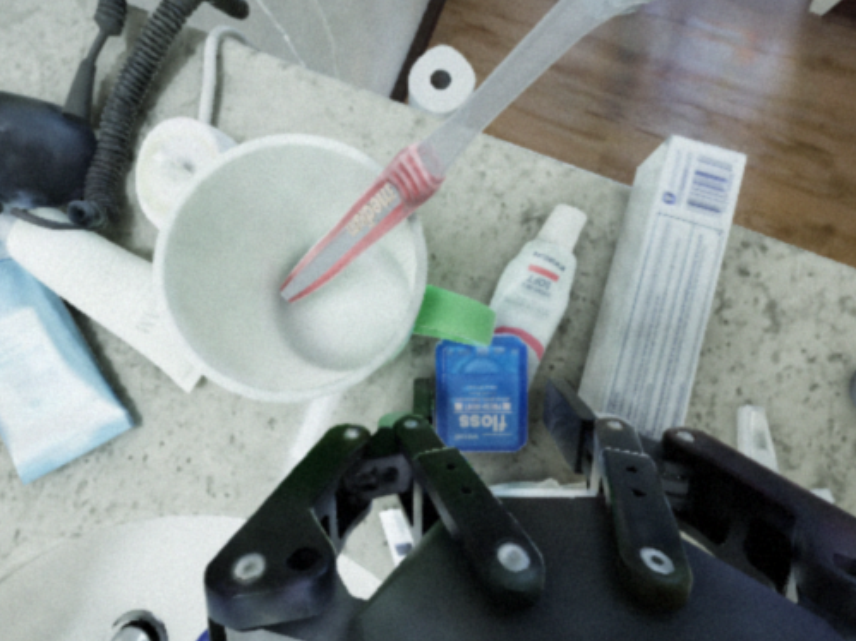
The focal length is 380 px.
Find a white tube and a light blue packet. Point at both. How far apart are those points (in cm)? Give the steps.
White tube: at (47, 254), depth ≈ 16.3 cm
Light blue packet: at (12, 371), depth ≈ 17.1 cm
Difference in the image plane ≈ 5.6 cm
Depth difference = 17.1 - 16.3 = 0.8 cm
Total distance = √(difference in the image plane² + depth difference²) = √(5.6² + 0.8²) = 5.7 cm
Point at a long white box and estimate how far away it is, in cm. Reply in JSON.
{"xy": [645, 376], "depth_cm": 15.7}
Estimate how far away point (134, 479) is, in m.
0.18
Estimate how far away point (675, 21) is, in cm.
111.8
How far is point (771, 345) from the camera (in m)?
0.19
